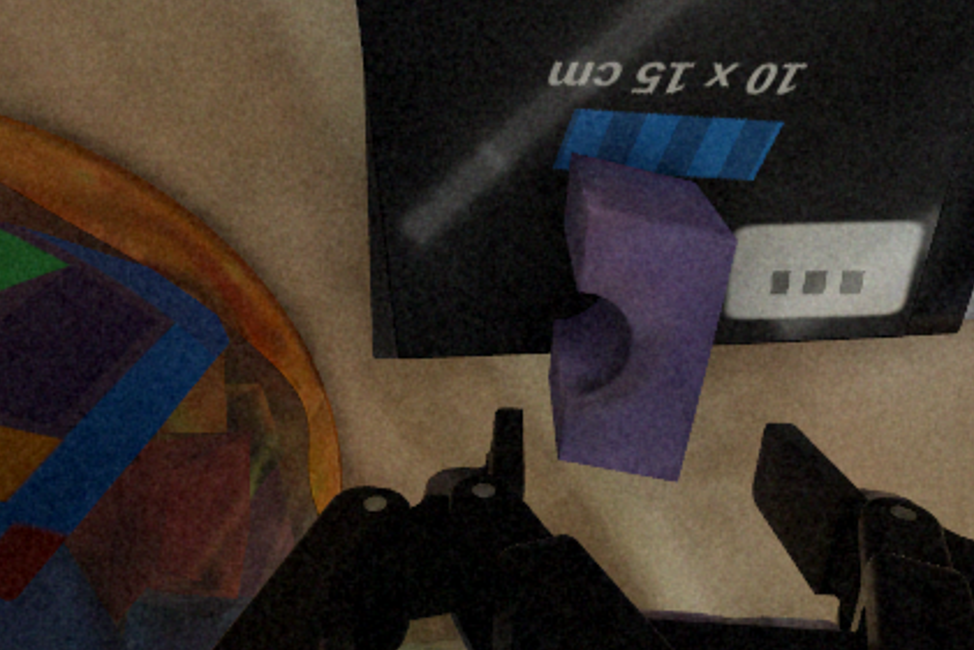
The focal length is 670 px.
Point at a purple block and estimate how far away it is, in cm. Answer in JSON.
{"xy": [648, 239], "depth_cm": 14.4}
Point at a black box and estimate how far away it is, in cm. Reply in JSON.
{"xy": [792, 102], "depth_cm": 17.1}
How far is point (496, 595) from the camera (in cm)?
9.9
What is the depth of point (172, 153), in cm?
22.8
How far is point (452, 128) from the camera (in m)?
0.170
